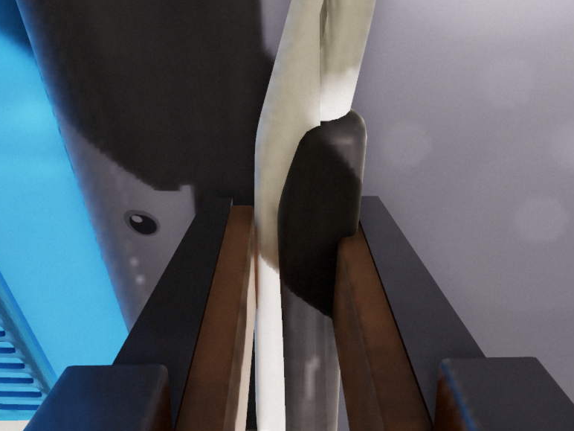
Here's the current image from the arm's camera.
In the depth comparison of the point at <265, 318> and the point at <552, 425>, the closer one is the point at <552, 425>.
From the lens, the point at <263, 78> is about 88mm away.
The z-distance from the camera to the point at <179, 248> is 65mm.
